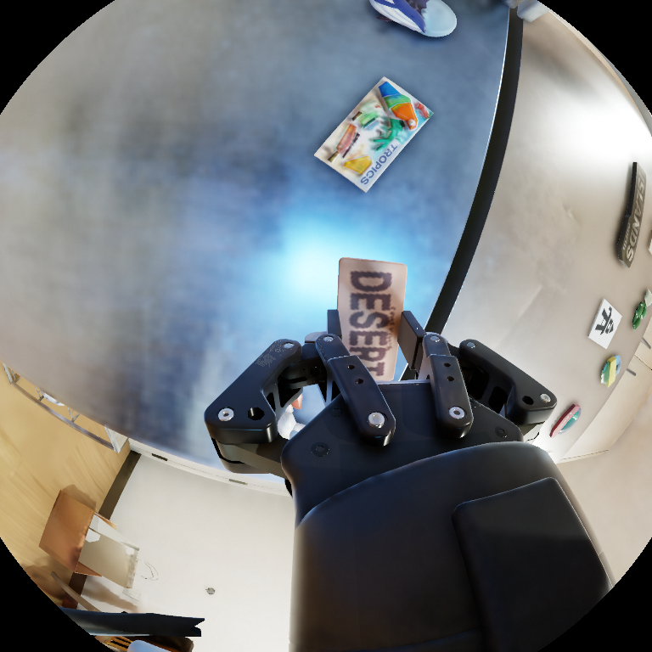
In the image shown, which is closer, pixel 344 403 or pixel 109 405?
pixel 344 403

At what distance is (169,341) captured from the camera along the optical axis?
0.23 m

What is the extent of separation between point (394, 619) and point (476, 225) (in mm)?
252

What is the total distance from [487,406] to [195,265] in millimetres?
225

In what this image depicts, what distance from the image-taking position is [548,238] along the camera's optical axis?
0.19 meters

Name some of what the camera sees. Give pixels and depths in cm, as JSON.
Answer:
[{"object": "white magnet", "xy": [609, 317], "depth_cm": 22.0}, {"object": "colourful rectangular magnet", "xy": [385, 109], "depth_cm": 14.3}, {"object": "shoe rack", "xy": [118, 438], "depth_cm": 57.2}]

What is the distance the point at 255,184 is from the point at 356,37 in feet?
0.49

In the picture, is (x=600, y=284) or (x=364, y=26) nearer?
(x=364, y=26)

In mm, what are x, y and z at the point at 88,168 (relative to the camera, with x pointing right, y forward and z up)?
(-225, 150, 150)

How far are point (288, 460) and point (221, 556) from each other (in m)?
1.95

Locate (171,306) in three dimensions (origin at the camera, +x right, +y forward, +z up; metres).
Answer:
(-0.140, 0.215, 0.018)

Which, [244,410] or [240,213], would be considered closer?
[244,410]

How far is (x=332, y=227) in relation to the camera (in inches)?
7.49

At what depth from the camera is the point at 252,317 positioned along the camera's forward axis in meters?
0.22

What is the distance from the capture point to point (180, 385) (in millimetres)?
255

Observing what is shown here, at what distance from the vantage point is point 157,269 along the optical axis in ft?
0.66

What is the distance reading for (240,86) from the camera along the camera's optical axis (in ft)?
0.45

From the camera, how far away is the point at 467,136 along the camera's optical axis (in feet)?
0.51
